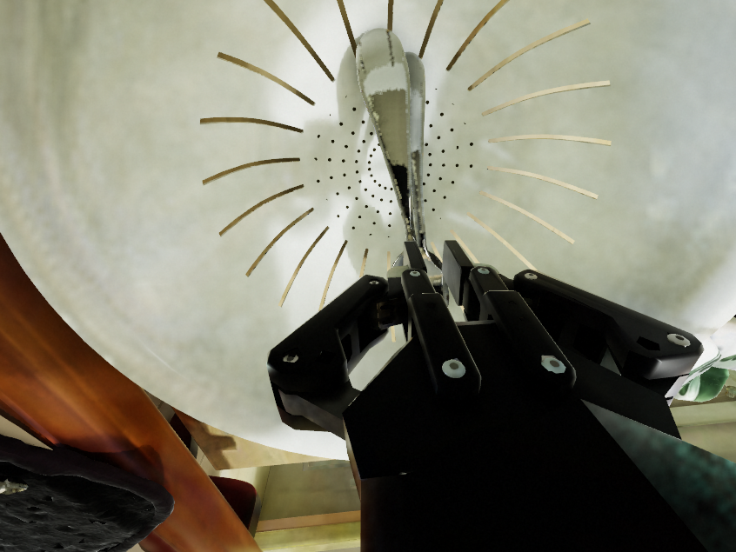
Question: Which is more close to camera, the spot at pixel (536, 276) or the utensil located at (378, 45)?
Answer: That would be the spot at pixel (536, 276).

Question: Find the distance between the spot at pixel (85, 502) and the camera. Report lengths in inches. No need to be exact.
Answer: 7 in.

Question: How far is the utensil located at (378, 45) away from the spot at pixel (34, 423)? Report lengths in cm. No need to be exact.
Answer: About 25 cm apart.

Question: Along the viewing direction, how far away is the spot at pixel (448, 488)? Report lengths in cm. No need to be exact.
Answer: I'd say 4 cm.

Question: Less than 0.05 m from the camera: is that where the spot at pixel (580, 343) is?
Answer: nope

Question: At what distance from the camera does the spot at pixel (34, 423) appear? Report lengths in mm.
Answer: It's roughly 142 mm from the lens.

